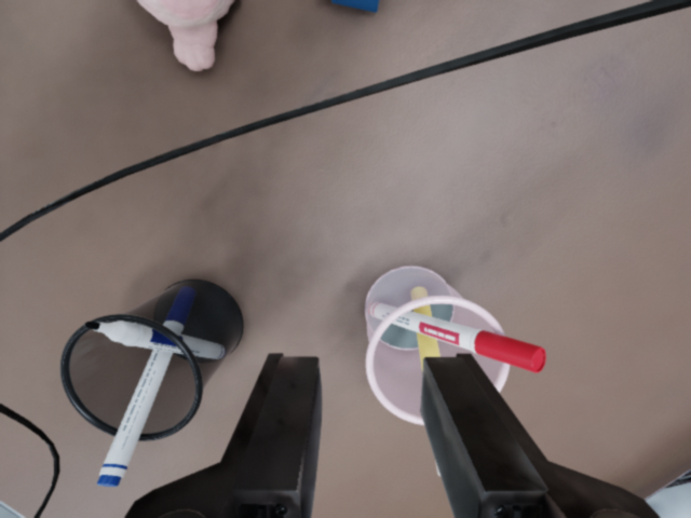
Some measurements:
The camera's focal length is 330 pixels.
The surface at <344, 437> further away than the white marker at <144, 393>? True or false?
true
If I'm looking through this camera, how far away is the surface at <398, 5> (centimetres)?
24.5cm
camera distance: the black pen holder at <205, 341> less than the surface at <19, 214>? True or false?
true
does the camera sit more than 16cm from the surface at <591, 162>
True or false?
true
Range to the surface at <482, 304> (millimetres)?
297mm
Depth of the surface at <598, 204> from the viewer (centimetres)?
27.6cm
